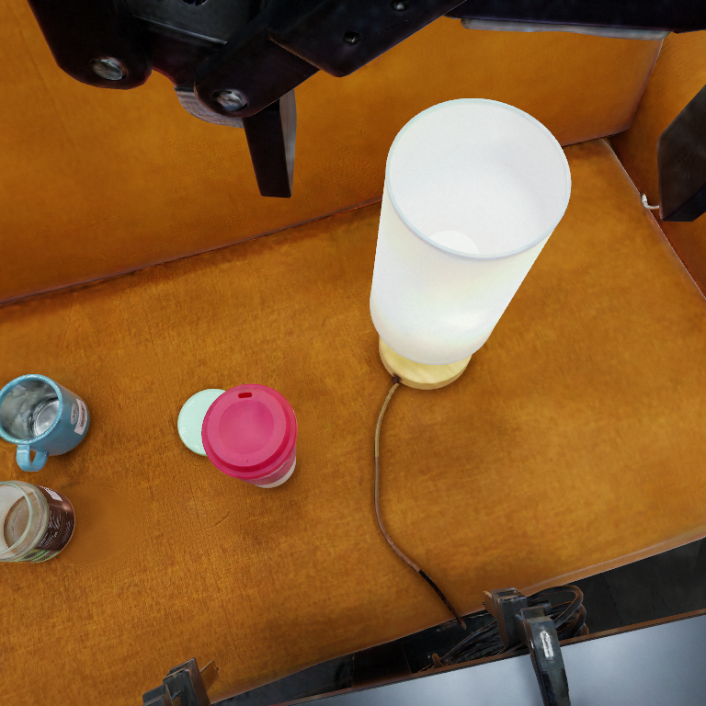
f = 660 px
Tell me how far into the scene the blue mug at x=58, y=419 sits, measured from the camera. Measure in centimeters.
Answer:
About 75.8 centimeters.
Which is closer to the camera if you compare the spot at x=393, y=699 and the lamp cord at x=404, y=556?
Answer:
The nearer one is the spot at x=393, y=699.
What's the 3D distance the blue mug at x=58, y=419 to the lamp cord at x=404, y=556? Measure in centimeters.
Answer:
Roughly 43.1 centimeters in a straight line.
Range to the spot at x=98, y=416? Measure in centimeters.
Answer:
The depth is 84.3 centimeters.
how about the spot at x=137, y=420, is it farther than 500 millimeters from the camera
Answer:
Yes.
